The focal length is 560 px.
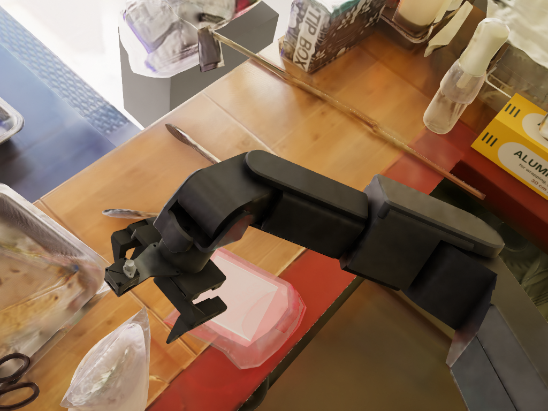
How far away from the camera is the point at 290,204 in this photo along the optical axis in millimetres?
603

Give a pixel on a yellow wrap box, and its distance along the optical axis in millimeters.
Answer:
[516,119], 1159 millimeters

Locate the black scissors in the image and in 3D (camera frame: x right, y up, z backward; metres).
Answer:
(18,386), at (-0.354, -0.251, -0.771)

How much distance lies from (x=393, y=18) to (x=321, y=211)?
0.94 m

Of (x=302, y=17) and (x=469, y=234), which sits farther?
(x=302, y=17)

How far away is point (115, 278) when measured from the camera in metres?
0.54

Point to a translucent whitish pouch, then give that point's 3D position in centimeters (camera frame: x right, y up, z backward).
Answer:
[107, 370], at (-19.2, -19.1, -64.3)

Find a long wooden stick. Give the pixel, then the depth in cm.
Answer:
[211,51], 129.0 cm

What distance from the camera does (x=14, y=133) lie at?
3.632 feet

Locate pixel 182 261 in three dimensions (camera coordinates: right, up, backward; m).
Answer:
(-0.098, -0.061, -0.599)

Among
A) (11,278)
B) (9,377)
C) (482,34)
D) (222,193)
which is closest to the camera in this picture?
(222,193)

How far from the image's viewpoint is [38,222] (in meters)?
0.92

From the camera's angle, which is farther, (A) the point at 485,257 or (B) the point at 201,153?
(B) the point at 201,153

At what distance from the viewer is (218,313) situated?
63.4 cm

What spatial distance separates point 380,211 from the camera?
23.75 inches

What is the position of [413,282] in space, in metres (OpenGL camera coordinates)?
(0.165, -0.090, -0.656)

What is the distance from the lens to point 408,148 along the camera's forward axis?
3.919ft

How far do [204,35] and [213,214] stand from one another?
841 mm

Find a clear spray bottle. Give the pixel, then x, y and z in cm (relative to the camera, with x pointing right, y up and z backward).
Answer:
[456,78], at (36.8, 25.6, -112.4)

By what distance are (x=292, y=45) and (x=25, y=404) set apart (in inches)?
34.68

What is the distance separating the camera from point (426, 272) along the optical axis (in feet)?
2.12

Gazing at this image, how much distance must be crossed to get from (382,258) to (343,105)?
667mm
